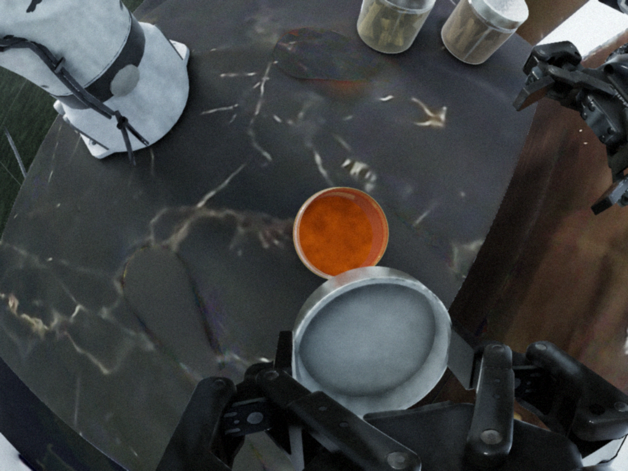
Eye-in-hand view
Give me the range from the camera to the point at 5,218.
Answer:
Somewhere near 1022 mm.
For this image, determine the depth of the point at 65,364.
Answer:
Estimated at 336 mm.
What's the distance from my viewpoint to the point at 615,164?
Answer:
It's roughly 165 mm from the lens.
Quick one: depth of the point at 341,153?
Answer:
Looks like 365 mm.
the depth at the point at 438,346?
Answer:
Estimated at 151 mm.
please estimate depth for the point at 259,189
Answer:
359 mm.
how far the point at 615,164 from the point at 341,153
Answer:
Roughly 284 mm.
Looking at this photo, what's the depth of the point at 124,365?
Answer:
I'd say 342 mm.
